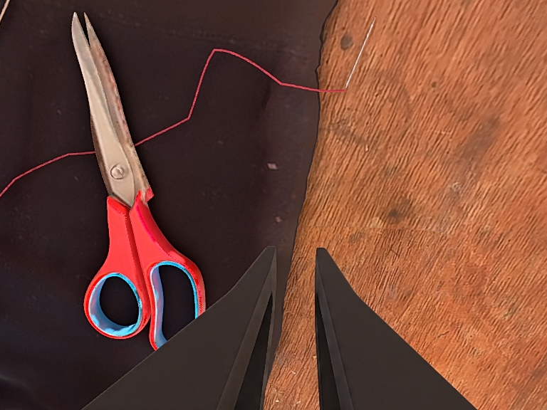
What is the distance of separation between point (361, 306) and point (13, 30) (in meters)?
0.225

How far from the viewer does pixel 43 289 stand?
0.229 metres

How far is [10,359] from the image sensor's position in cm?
24.8

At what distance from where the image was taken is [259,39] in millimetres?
176

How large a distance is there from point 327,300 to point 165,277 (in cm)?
16.5

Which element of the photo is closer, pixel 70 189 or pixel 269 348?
pixel 269 348

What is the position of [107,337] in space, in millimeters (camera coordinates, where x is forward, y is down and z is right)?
(235, 91, -113)

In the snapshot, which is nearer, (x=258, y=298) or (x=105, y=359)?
(x=258, y=298)

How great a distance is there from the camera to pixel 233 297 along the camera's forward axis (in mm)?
78

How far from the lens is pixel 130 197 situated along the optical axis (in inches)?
7.76

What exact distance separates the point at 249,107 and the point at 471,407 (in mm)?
168

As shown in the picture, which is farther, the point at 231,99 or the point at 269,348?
the point at 231,99

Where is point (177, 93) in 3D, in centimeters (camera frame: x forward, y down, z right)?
(18.6, -6.0, -5.2)

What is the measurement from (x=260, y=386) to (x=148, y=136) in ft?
0.494

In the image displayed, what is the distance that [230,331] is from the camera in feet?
0.213

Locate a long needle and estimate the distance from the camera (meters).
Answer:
(6,8), 0.180 meters

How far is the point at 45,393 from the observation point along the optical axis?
0.835 ft

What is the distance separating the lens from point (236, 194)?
20.1 cm
